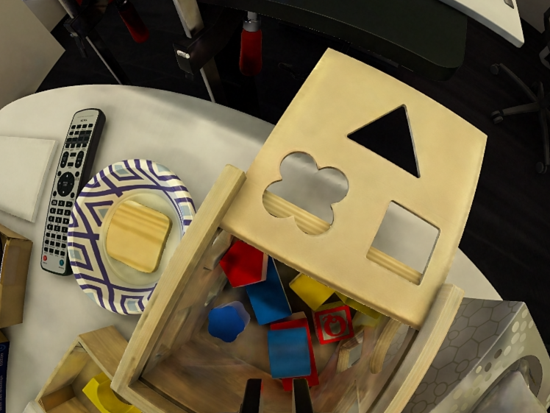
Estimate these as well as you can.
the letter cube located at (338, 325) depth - 213 mm
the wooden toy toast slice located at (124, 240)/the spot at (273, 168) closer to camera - the spot at (273, 168)
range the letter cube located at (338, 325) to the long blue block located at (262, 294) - 68 mm
